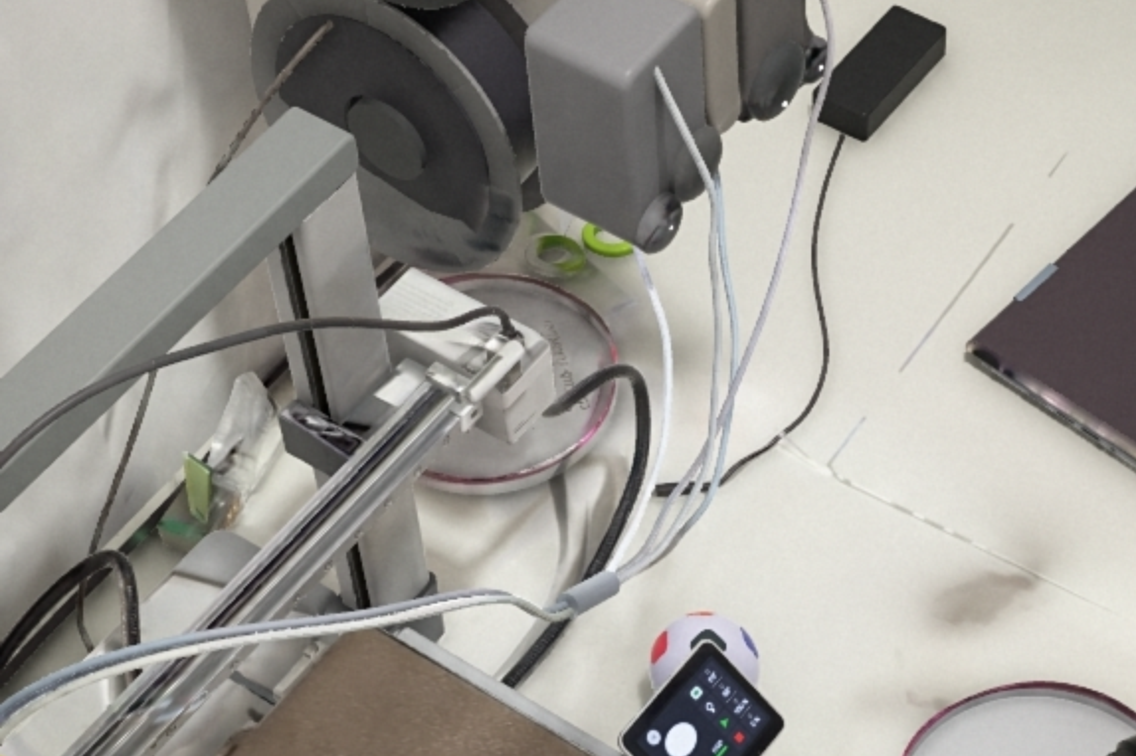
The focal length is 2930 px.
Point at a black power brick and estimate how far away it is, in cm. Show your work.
Pixel: (891, 62)
Edge pixels: (852, 48), (906, 96)
Span in pixels = √((906 - 852)² + (96 - 48)²) = 72 px
Actual span ≈ 5.1 cm
Distance from the camera = focal length × actual span / span in pixels = 2930 × 5.1 / 72 = 207.5 cm
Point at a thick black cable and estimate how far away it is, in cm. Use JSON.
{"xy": [612, 369], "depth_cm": 174.1}
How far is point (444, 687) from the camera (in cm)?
168.3
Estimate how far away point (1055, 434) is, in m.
1.881
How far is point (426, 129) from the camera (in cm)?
158.5
